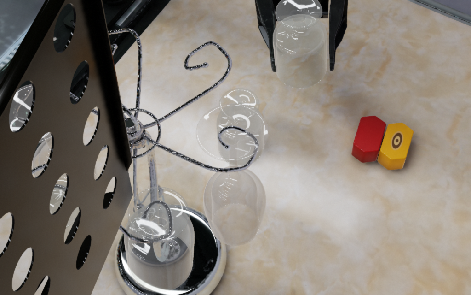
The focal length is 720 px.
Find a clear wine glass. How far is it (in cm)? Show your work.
Pixel: (307, 36)
Opposite edges: (273, 44), (327, 44)
Span in pixels = 327 - 273 = 54 px
True span: about 6.7 cm
Distance = focal length * true span / span in pixels = 720 * 6.7 / 54 = 89.3 cm
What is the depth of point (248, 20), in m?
1.21
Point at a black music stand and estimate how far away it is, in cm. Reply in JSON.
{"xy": [99, 215], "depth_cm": 46.5}
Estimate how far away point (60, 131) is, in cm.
35.4
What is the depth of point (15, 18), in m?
1.22
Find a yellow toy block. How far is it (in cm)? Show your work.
Pixel: (389, 158)
Opposite edges: (388, 169), (402, 123)
Span in pixels = sqrt((402 - 388)^2 + (169 - 123)^2) = 48 px
True span: about 7.2 cm
Distance = focal length * true span / span in pixels = 720 * 7.2 / 48 = 108.0 cm
